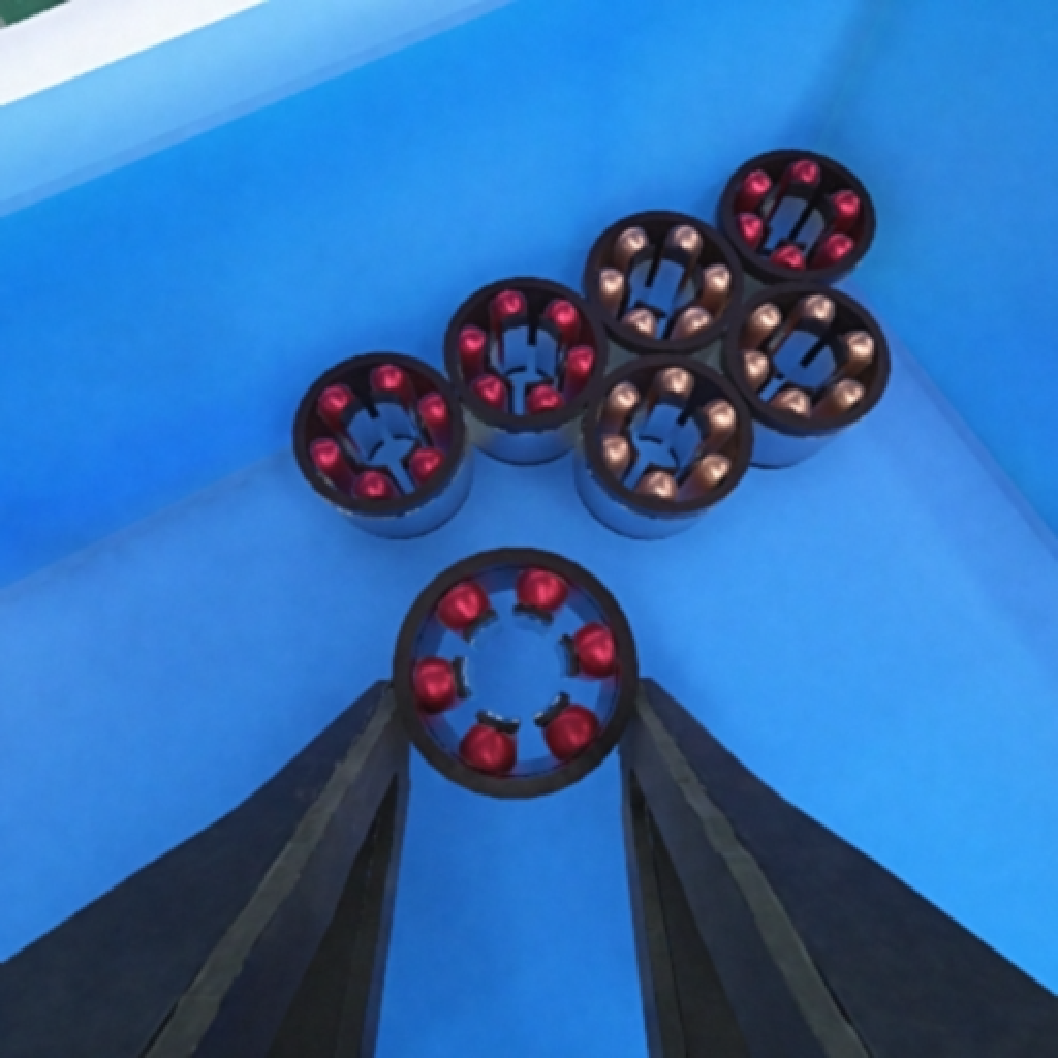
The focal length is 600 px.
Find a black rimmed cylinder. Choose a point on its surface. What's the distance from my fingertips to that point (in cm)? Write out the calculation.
Where the fingertips would meet: pixel (515, 710), depth ≈ 9.7 cm
Black rimmed cylinder: pixel (451, 602), depth ≈ 8.7 cm
Forward = object depth - fingertip depth = 8.7 - 9.7 = -1.0 cm
Right of the fingertips ≈ -0.9 cm
Down from the fingertips ≈ -1.9 cm
Straight-line distance = sqrt(forward^2 + right^2 + down^2) = sqrt((-1.0)^2 + (-0.9)^2 + (-1.9)^2) = 2.3 cm
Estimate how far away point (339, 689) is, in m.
0.133
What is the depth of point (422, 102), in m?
0.089
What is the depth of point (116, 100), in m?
0.078
